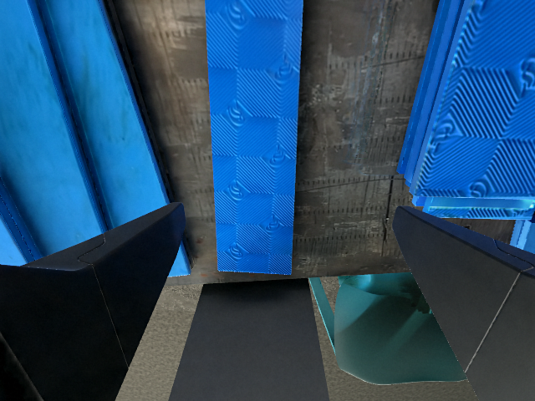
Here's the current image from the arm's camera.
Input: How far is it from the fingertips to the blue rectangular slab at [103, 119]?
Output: 20.2 centimeters
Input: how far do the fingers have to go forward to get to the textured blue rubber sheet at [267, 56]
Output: 12.8 centimeters
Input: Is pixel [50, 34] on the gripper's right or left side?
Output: Left
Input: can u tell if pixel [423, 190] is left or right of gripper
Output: Right
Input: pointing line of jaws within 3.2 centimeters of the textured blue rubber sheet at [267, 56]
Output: No
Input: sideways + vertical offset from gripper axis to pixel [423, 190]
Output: 8.8 centimeters to the right; 1.4 centimeters down
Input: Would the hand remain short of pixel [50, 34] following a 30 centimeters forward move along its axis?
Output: No
